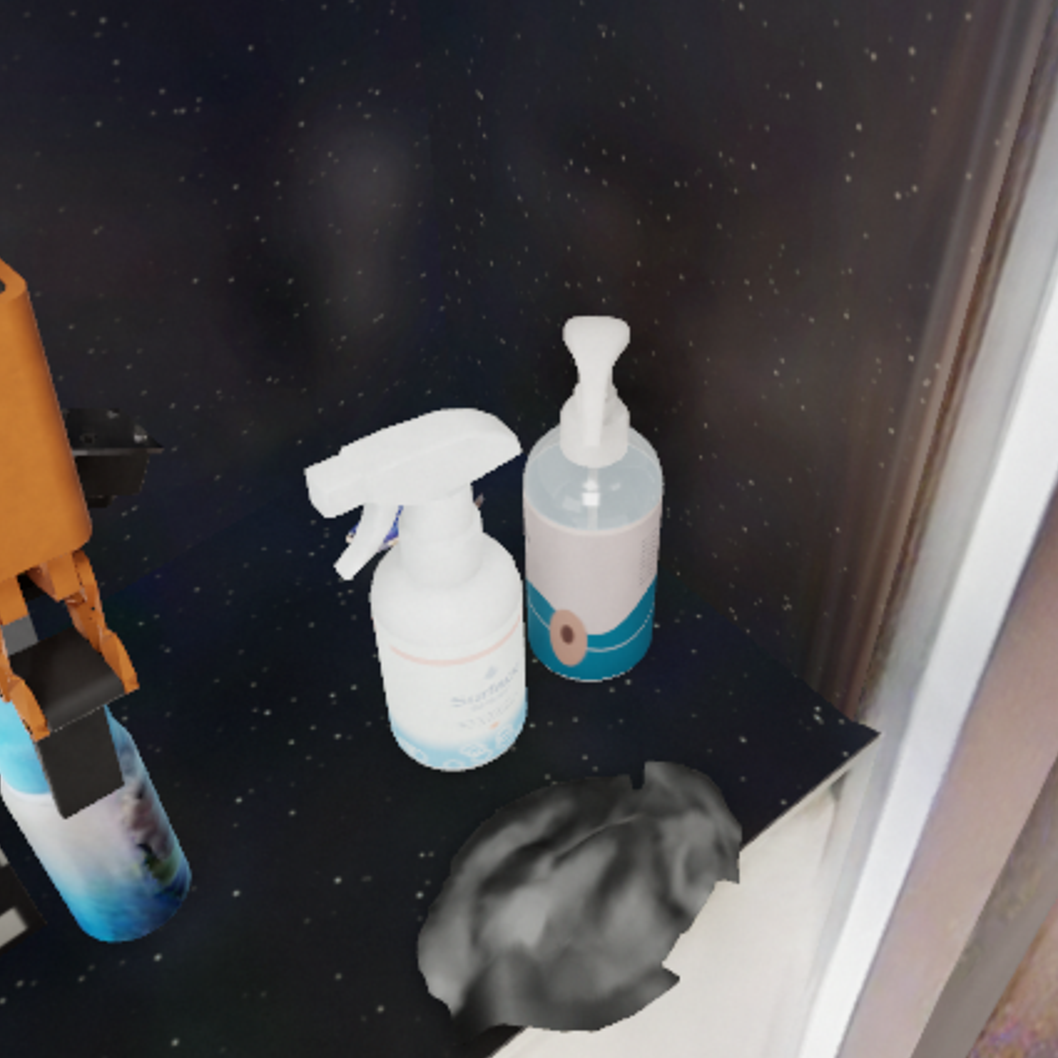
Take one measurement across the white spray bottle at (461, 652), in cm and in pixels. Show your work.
Actual size ~ 6.1 cm
Edge pixels: (381, 659), (522, 647)
Size in the image = sqrt((522 - 381)**2 + (659 - 647)**2) = 142 px
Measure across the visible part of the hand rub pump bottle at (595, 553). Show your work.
Actual size ~ 6.3 cm
Edge pixels: (525, 553), (657, 553)
Size in the image = 657 - 525 = 132 px
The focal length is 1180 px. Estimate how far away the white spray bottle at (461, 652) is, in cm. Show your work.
Depth = focal length * actual size / size in the image = 1180 * 6.1 / 142 = 50.7 cm
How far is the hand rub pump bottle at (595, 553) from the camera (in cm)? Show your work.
Depth = focal length * actual size / size in the image = 1180 * 6.3 / 132 = 56.3 cm
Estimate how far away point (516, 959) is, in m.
0.485
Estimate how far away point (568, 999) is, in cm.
47.5
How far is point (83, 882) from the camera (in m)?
0.439
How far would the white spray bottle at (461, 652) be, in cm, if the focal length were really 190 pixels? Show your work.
Depth = focal length * actual size / size in the image = 190 * 6.1 / 142 = 8.2 cm
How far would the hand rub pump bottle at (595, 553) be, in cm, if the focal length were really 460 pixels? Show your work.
Depth = focal length * actual size / size in the image = 460 * 6.3 / 132 = 22.0 cm
